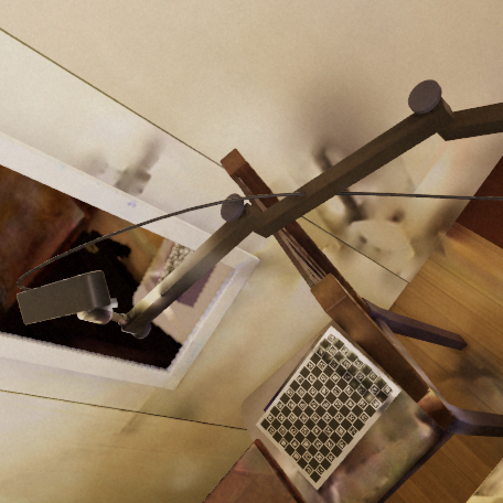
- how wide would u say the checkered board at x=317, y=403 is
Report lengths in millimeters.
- 186 millimetres
